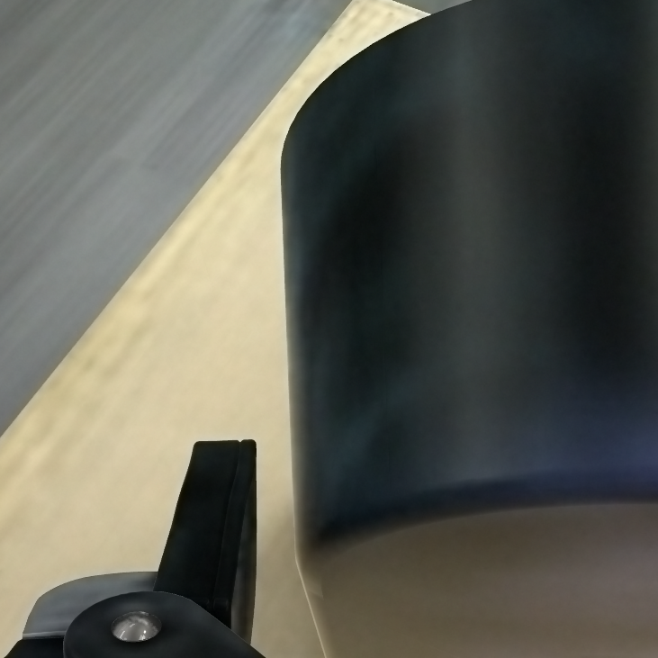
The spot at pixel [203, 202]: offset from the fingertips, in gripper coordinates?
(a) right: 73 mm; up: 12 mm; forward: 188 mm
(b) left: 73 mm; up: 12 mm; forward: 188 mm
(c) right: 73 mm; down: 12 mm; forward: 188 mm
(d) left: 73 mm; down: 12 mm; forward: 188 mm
(d)
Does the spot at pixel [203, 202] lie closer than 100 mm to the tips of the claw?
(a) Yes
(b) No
(b)
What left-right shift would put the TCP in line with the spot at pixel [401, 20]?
Left: 18 mm
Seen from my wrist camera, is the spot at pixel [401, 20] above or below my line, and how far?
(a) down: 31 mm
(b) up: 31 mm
(b)
